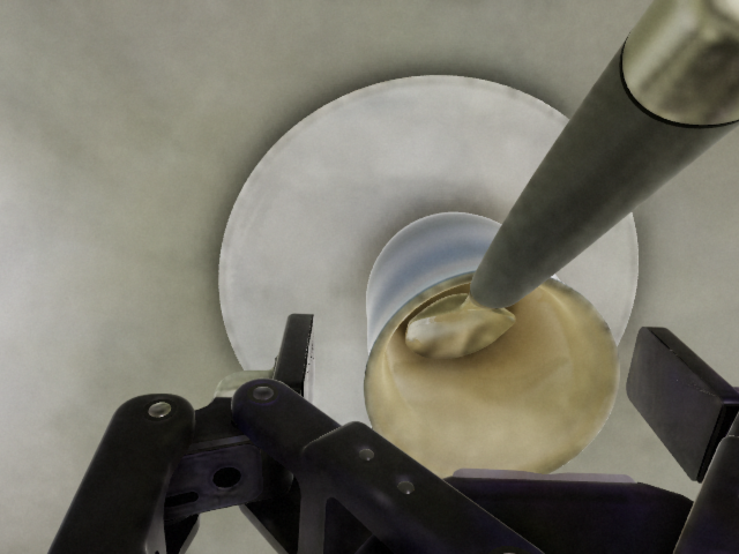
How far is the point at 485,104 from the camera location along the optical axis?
177 millimetres

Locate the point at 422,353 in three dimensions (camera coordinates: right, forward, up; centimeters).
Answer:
(1.7, 19.5, -2.6)

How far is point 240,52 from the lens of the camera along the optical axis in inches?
7.15

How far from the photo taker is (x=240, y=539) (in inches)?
10.02

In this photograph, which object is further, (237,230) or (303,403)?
(237,230)

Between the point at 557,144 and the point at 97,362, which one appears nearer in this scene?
the point at 557,144

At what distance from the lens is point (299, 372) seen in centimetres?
12.4

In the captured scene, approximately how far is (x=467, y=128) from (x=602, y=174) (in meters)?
0.121

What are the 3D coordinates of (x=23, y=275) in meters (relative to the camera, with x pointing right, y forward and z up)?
(-0.125, 0.206, 0.001)

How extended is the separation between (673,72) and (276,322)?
170 millimetres

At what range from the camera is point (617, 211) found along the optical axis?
75 millimetres

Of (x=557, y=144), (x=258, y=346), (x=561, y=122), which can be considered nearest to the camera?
(x=557, y=144)

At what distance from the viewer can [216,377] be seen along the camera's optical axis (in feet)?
0.736

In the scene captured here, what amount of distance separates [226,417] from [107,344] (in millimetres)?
126

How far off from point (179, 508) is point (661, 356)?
0.381ft

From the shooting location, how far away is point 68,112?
0.186m

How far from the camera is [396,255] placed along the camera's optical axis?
171mm

